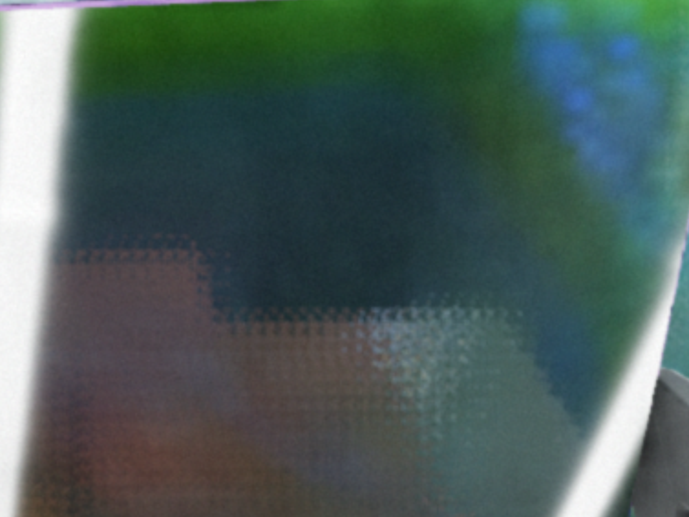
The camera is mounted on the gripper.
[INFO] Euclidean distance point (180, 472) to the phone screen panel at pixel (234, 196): 1.3 inches
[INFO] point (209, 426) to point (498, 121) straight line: 1.7 inches
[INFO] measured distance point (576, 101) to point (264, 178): 1.1 inches
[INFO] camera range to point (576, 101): 3.7 inches
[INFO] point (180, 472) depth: 4.5 inches
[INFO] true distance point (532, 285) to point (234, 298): 1.1 inches
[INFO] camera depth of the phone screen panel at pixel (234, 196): 3.8 inches
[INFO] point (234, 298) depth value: 4.0 inches
